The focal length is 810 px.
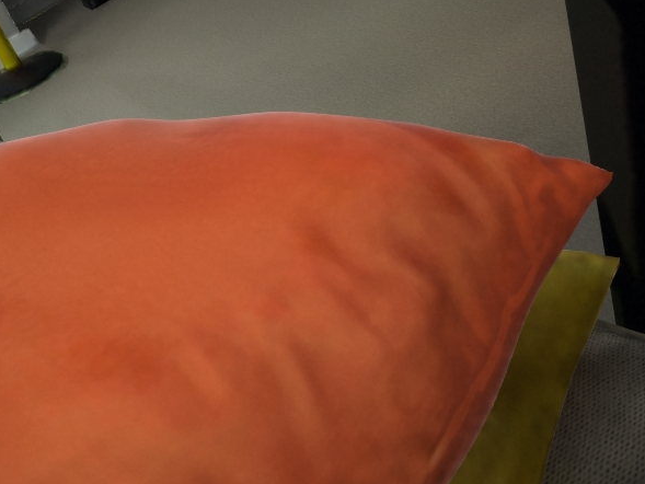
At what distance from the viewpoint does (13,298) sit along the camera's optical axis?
27.0 centimetres

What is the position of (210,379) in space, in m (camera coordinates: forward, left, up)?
(0.229, 0.032, -0.039)

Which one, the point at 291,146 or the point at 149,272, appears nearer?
the point at 149,272

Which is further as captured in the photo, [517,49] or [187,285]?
[517,49]

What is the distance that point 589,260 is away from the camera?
1.404ft

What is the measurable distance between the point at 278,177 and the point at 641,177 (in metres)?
0.30

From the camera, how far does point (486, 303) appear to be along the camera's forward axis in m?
0.29

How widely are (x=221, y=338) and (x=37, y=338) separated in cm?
6.0

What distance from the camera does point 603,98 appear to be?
1.638 feet

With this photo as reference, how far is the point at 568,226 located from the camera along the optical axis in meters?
0.32

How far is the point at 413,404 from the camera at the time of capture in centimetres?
24.9

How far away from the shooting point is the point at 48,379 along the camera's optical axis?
233 mm

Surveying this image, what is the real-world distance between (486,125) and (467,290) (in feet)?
4.62

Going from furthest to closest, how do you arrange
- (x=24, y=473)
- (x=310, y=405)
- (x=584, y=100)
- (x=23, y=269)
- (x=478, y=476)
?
1. (x=584, y=100)
2. (x=478, y=476)
3. (x=23, y=269)
4. (x=310, y=405)
5. (x=24, y=473)

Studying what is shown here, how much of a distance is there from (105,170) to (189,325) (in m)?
0.11

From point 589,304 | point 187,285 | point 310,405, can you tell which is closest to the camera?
point 310,405

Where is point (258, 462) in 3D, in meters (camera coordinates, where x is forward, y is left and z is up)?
(0.220, 0.017, -0.060)

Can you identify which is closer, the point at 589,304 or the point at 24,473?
the point at 24,473

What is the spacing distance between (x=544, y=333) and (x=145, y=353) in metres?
0.23

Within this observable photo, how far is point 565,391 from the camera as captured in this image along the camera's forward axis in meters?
0.39

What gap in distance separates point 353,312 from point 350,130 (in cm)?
8.8

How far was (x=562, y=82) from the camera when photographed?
5.508 ft

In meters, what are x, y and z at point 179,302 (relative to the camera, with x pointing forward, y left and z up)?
(0.251, 0.045, -0.019)
